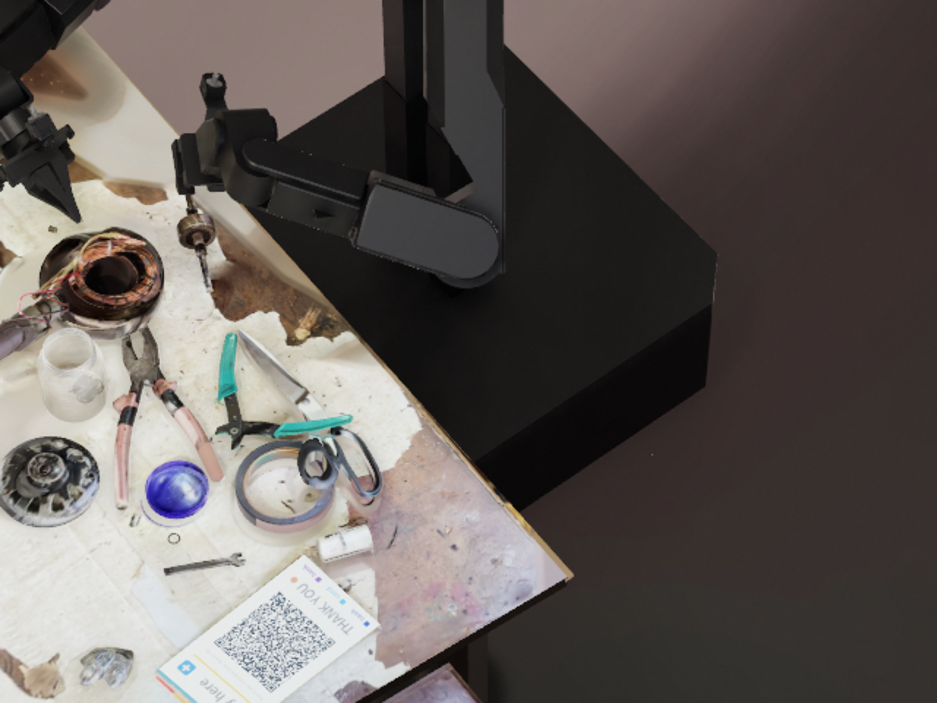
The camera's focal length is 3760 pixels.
Q: For a two-finger grasp, how wide is the clear plastic jar at pixel (x=73, y=365), in m?
A: about 0.08 meters
Q: What size is the clear plastic jar at pixel (x=73, y=365) along its longest edge, in m?
A: about 0.12 meters
Q: Would you mind estimating how wide the blue plastic jar lid is, in m?
A: about 0.07 meters
Q: How far is the stator housing from where the picture was taken, in m?
A: about 4.56 meters
